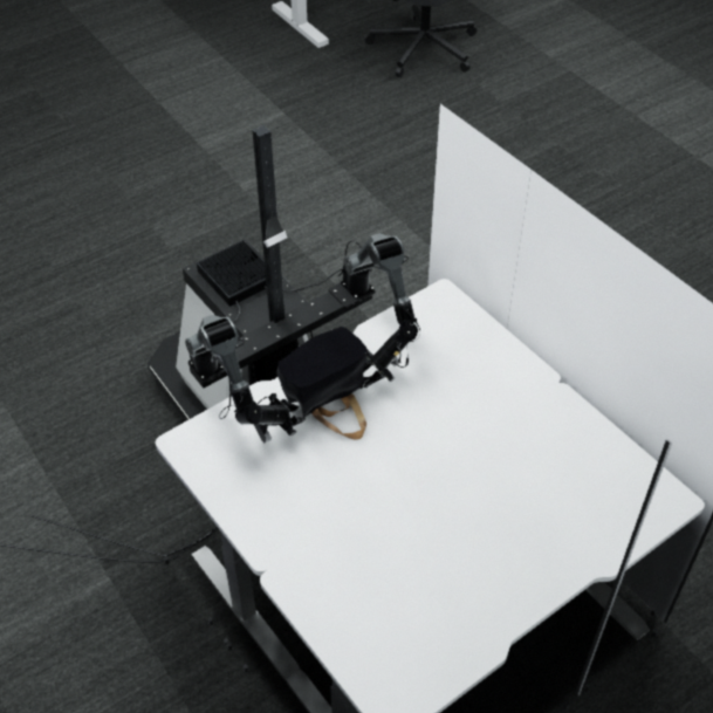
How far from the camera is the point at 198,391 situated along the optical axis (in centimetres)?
405.2

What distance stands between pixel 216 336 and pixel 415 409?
71.1 centimetres

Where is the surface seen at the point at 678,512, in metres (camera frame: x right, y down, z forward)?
(0.937, 0.453, 3.111)

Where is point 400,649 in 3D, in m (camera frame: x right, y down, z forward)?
(0.118, 0.777, 2.828)

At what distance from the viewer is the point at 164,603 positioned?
147.30 inches

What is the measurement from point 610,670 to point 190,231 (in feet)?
8.986

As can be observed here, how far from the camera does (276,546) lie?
9.963ft

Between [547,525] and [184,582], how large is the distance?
4.608ft

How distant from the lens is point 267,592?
294.5cm

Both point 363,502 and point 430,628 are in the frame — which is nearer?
point 430,628

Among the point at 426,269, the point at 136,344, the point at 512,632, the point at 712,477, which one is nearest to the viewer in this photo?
the point at 512,632

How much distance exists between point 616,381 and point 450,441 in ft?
1.763

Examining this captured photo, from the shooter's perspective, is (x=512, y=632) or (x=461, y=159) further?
(x=461, y=159)

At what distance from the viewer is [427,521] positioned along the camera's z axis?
3.091 metres

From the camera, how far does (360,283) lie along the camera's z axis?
3607 mm

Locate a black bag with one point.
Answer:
(320, 378)

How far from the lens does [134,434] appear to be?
4.233 m

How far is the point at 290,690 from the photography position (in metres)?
3.531
